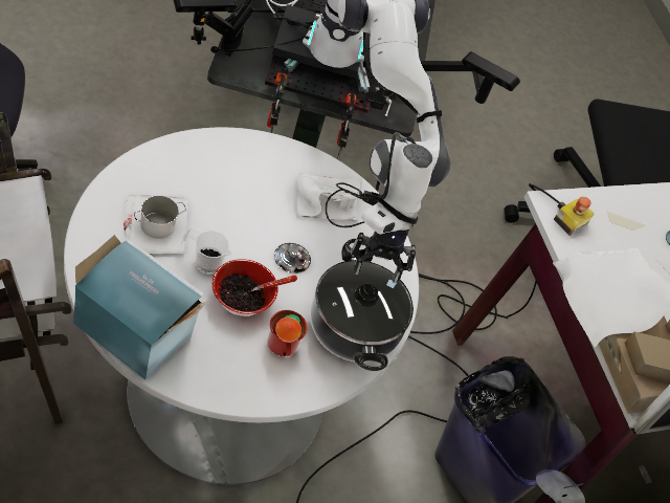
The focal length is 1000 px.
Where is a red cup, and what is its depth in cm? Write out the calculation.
Location: (275, 345)
Edge pixels: (274, 354), (295, 312)
Span in the image = √((295 - 274)² + (354 - 312)²) = 47 px
Real span ≈ 11.2 cm
Distance = focal length · real span / span in the image = 1000 · 11.2 / 47 = 238.3 cm
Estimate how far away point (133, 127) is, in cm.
375.7
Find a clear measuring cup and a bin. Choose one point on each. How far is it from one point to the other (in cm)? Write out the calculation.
Clear measuring cup: at (203, 240), depth ≈ 250.9 cm
Bin: at (503, 403), depth ≈ 296.4 cm
Difference in the image plane ≈ 95.2 cm
Depth difference = 296.4 - 250.9 = 45.5 cm
Straight-line distance = √(difference in the image plane² + depth difference²) = √(95.2² + 45.5²) = 105.5 cm
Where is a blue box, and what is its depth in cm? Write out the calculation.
Location: (116, 307)
Edge pixels: (80, 263), (183, 343)
Span in the image = √((183 - 80)² + (343 - 263)²) = 130 px
Real span ≈ 30.3 cm
Distance = focal length · real span / span in the image = 1000 · 30.3 / 130 = 233.1 cm
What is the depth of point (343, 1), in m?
2.354
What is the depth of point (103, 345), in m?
2.321
